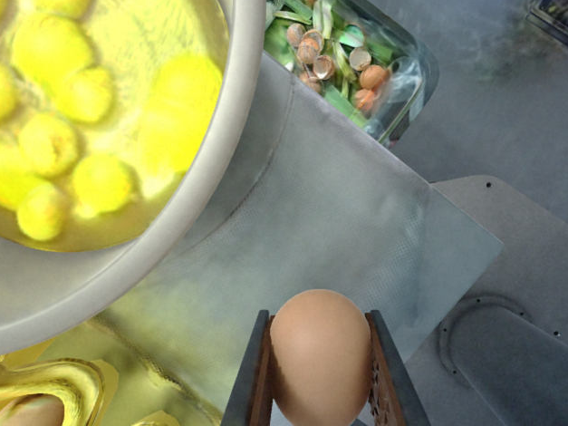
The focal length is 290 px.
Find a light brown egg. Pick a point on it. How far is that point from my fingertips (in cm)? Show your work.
Where the fingertips would meet: pixel (319, 337), depth ≈ 11.9 cm
Light brown egg: pixel (318, 379), depth ≈ 9.0 cm
Forward = object depth − fingertip depth = 9.0 − 11.9 = -2.9 cm
Right of the fingertips ≈ -0.1 cm
Down from the fingertips ≈ 0.0 cm
Distance = √(forward² + right² + down²) = √((-2.9)² + (-0.1)² + 0.0²) = 2.9 cm
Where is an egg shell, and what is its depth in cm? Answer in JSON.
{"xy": [307, 52], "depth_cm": 51.9}
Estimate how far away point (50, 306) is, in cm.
10.0
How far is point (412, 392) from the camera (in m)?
0.080
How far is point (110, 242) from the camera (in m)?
0.166
